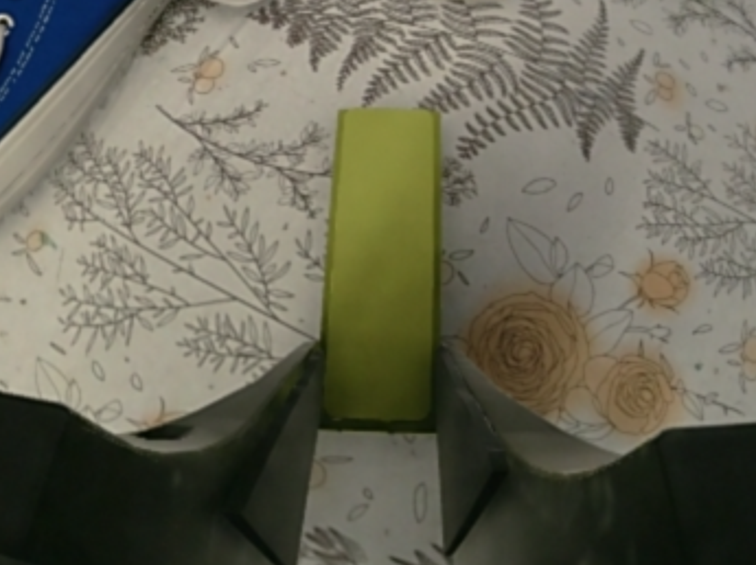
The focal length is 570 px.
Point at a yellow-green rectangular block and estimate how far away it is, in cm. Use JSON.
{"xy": [395, 369], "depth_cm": 13.9}
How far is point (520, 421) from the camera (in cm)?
8.9
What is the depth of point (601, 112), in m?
0.195
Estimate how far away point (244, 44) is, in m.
0.203
